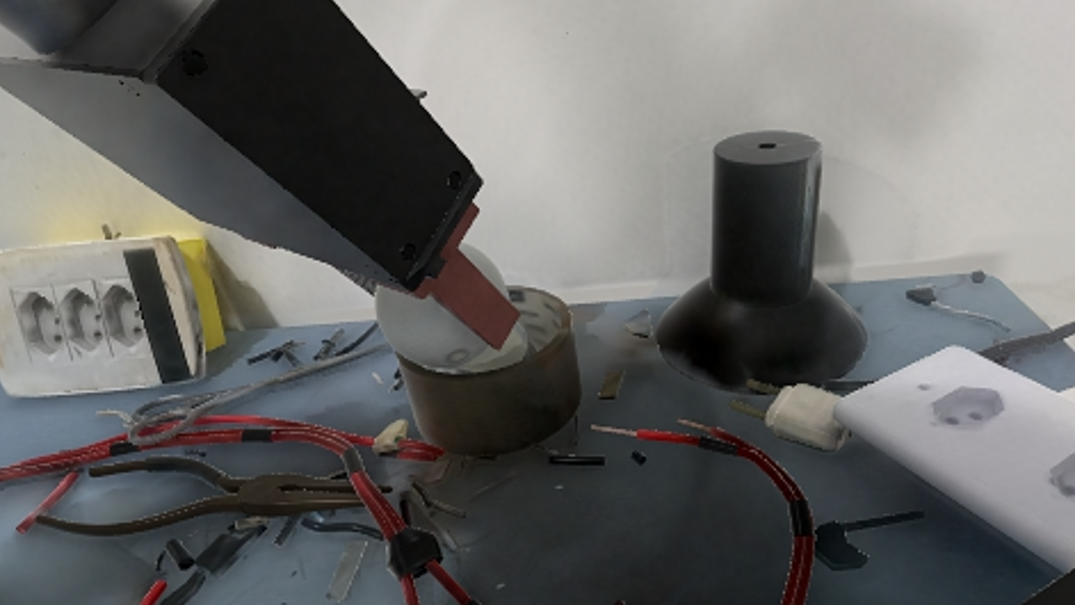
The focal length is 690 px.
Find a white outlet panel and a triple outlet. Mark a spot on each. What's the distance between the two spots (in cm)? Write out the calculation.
White outlet panel: at (1041, 476), depth: about 24.2 cm
Triple outlet: at (90, 341), depth: about 40.0 cm
Gap in the image plane: about 45.3 cm
Depth gap = 40.0 - 24.2 = 15.8 cm
Total distance = sqrt(gap in the image plane^2 + depth gap^2) = sqrt(45.3^2 + 15.8^2) = 48.0 cm
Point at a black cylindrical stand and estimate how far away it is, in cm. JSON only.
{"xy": [729, 332], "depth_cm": 35.1}
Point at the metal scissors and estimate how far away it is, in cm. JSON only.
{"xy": [295, 373], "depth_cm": 39.0}
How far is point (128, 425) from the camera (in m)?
0.37
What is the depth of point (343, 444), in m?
0.32
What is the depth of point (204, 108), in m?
0.15
